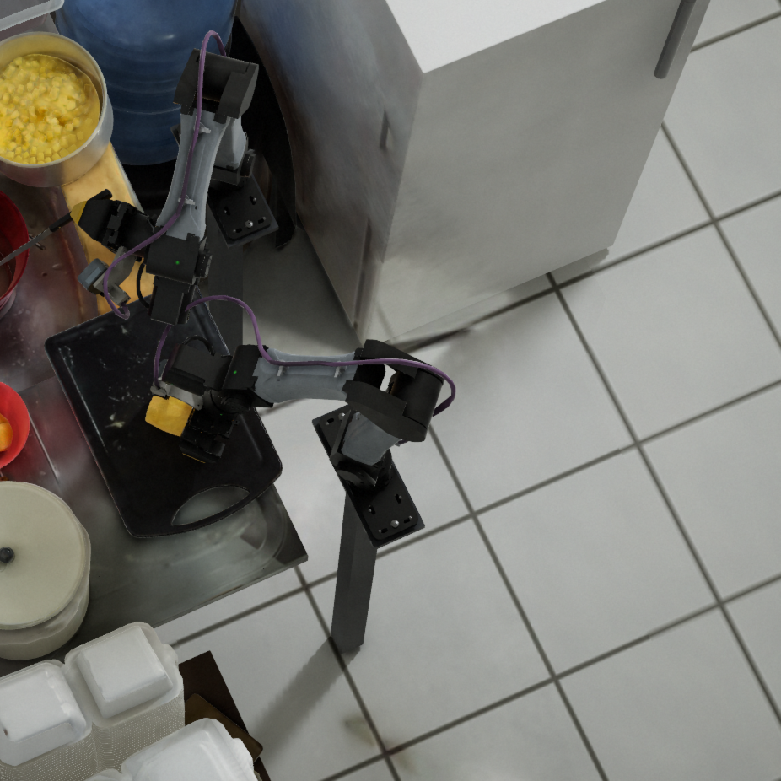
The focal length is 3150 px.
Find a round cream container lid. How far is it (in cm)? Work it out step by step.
Location: (8, 537)
Edge pixels: (10, 480), (10, 628)
Apparent span = 628 - 480 = 148 px
True span: about 20.3 cm
Depth = focal length * true span / apparent span = 3150 * 20.3 / 148 = 432.1 cm
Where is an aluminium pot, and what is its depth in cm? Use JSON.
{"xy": [4, 49], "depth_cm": 460.8}
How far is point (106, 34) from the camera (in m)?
4.92
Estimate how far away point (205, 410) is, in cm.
439.2
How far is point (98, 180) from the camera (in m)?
4.63
